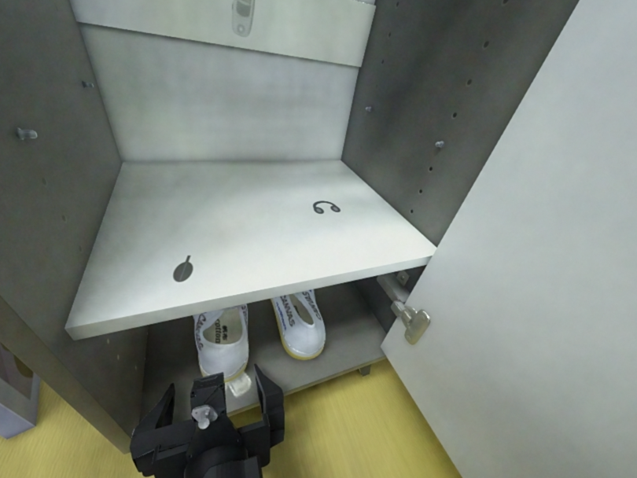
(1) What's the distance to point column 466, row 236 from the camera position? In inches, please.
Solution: 10.4
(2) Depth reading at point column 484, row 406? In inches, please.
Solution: 10.7
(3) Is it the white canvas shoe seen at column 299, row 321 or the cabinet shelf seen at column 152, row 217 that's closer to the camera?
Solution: cabinet shelf
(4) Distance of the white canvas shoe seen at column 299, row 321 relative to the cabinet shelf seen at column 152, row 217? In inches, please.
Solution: 9.0
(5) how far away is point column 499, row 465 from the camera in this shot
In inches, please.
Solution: 10.5
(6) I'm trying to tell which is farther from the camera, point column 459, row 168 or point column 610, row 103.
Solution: point column 459, row 168
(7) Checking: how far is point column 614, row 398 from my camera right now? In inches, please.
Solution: 7.2
